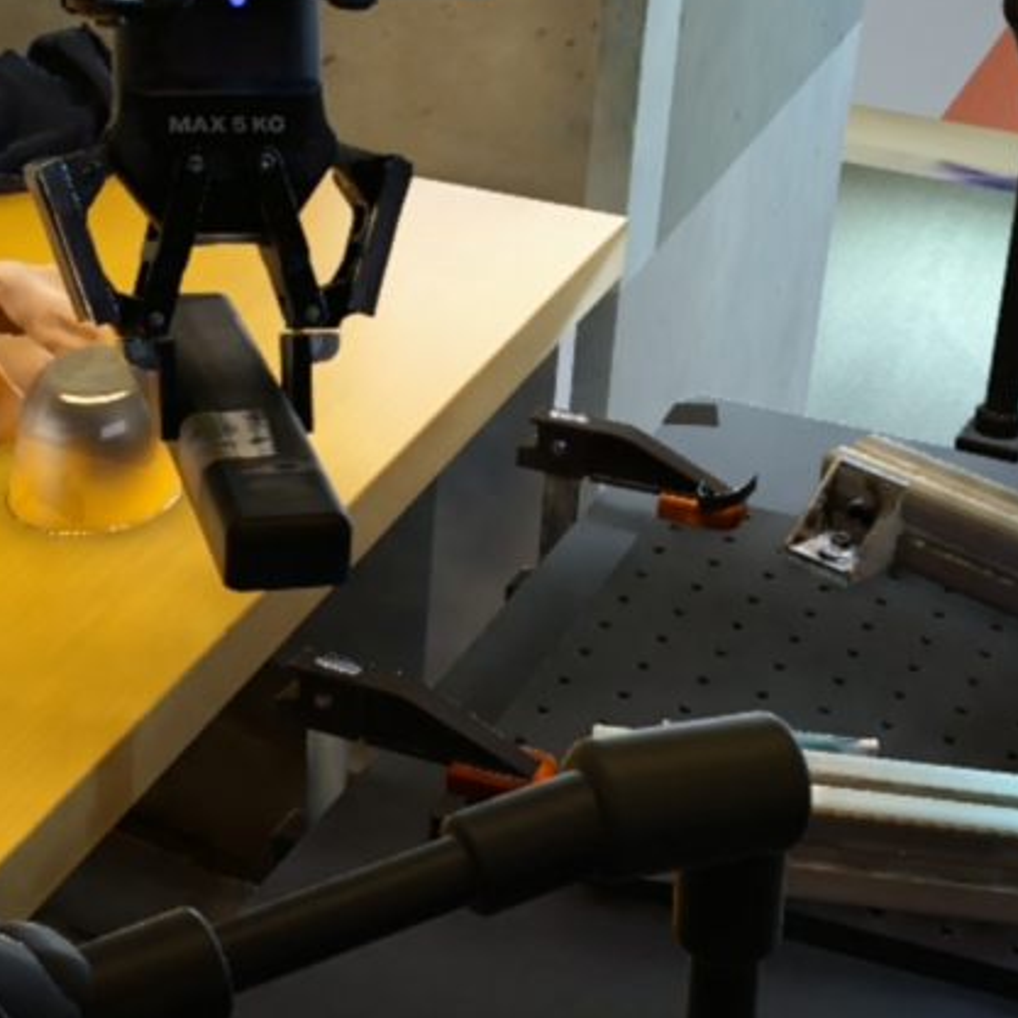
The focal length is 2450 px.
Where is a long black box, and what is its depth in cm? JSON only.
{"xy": [228, 438], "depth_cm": 87.2}
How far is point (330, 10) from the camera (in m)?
1.510
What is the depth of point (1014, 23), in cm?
116.5
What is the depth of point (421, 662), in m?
1.702
